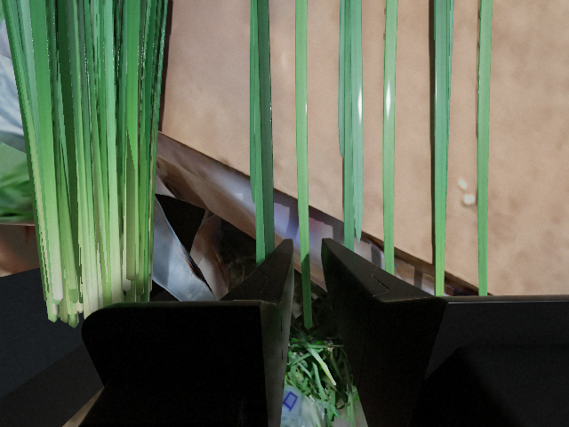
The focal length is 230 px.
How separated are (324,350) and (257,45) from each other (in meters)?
0.45

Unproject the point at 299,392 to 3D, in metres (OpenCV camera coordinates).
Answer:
(0.027, 0.324, 0.425)

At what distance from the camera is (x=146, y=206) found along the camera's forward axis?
0.10 metres

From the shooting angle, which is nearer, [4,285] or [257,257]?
[257,257]

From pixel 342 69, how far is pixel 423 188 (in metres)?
0.07

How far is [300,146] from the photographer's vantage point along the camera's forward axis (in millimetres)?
116

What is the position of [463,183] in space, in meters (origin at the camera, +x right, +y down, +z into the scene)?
(0.088, -0.015, 0.115)

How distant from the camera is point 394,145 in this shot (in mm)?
115

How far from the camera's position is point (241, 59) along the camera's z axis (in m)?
0.12

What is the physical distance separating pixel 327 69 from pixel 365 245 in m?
0.09

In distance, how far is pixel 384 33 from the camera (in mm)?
114

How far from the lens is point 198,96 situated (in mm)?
117

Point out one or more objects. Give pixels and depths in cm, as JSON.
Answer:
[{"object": "green leaf", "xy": [303, 196], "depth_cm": 11.7}, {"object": "green onion stalk", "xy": [355, 171], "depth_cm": 11.3}]

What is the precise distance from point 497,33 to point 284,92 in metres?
0.11

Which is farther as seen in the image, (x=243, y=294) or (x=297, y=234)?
(x=297, y=234)

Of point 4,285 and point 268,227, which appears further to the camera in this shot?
point 4,285

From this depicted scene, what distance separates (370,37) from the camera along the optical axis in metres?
0.11

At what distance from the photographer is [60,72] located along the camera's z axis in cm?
9.3
